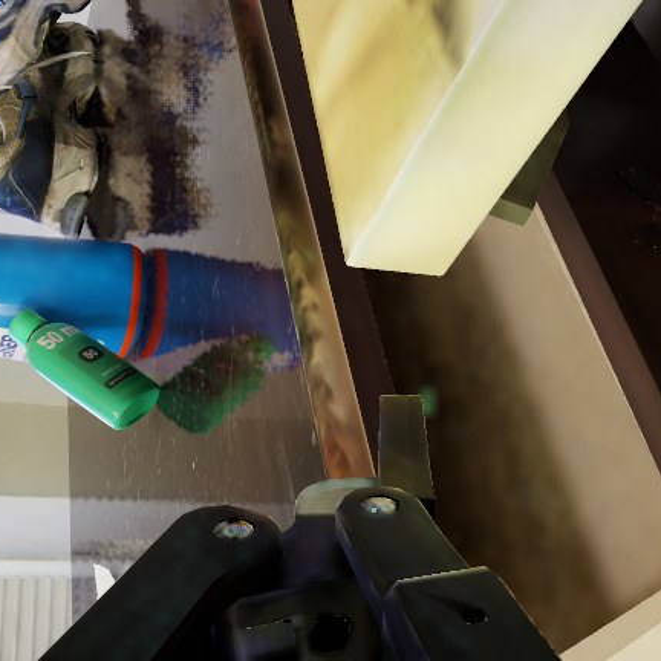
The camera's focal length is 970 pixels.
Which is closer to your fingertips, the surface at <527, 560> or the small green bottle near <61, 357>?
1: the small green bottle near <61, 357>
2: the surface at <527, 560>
2
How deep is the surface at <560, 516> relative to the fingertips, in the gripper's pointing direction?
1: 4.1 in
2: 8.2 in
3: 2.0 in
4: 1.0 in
2
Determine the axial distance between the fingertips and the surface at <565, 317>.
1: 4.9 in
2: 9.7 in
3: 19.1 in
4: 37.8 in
2
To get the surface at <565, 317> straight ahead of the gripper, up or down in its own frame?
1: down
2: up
1
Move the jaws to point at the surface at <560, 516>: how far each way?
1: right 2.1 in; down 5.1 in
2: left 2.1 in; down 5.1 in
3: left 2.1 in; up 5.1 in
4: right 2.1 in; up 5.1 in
1
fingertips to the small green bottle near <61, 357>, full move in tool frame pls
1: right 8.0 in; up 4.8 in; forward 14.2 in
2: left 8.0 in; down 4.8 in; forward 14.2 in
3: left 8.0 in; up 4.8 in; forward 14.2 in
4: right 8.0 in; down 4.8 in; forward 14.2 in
2
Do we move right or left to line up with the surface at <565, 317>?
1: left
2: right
2
